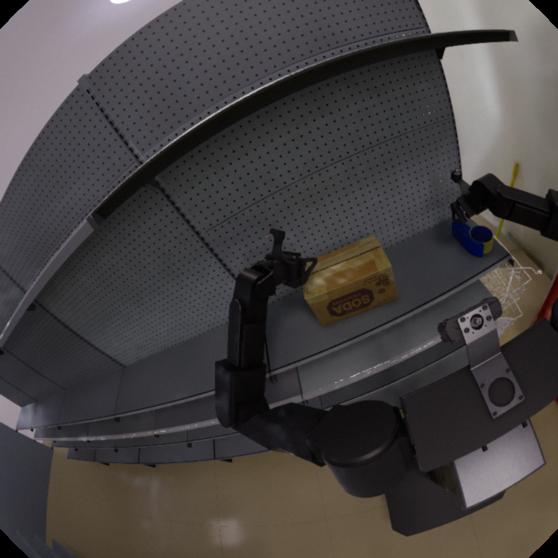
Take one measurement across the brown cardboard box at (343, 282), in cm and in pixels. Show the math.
True size ≈ 25.5 cm
Edge pixels: (304, 298), (390, 265)
Size in the image = √((390 − 304)² + (298 − 265)²) = 92 px
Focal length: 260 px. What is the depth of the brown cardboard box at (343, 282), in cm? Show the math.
Depth = focal length × true size / size in the image = 260 × 25.5 / 92 = 72.1 cm
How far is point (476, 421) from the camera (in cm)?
21.4
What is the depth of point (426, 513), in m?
0.695
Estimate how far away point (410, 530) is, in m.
0.668
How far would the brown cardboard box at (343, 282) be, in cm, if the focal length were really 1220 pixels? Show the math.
Depth = focal length × true size / size in the image = 1220 × 25.5 / 92 = 338.2 cm
